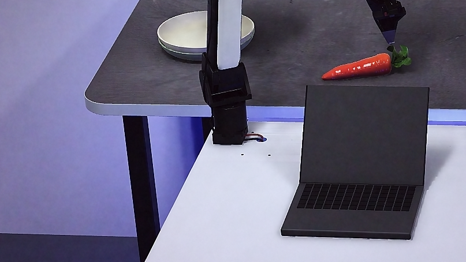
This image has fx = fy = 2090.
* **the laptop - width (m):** 0.22
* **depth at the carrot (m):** 4.03
